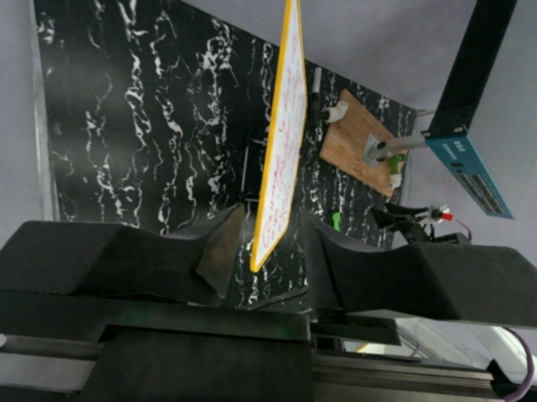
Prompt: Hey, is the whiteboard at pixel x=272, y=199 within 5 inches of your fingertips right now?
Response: yes

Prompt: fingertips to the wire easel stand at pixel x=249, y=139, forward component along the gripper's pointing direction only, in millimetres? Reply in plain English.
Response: For the fingertips to be even with the wire easel stand at pixel x=249, y=139, the arm must advance 267 millimetres.

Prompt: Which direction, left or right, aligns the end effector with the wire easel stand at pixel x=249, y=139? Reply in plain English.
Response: For alignment with the wire easel stand at pixel x=249, y=139, the direction of travel is left.

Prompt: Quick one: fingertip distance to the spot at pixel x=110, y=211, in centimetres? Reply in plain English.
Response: Measured from the fingertips, the spot at pixel x=110, y=211 is 34.5 centimetres away.

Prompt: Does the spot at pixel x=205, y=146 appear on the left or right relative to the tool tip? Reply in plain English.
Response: With the gripper as reference, the spot at pixel x=205, y=146 sits to the left.

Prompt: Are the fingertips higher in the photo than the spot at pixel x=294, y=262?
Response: Yes.

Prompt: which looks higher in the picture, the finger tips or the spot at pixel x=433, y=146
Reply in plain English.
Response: In the picture, the spot at pixel x=433, y=146 appears higher than the finger tips.

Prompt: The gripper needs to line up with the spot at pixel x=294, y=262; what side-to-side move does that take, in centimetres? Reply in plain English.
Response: I need to move sideways to line up with the spot at pixel x=294, y=262, and the move is 7.8 centimetres right.

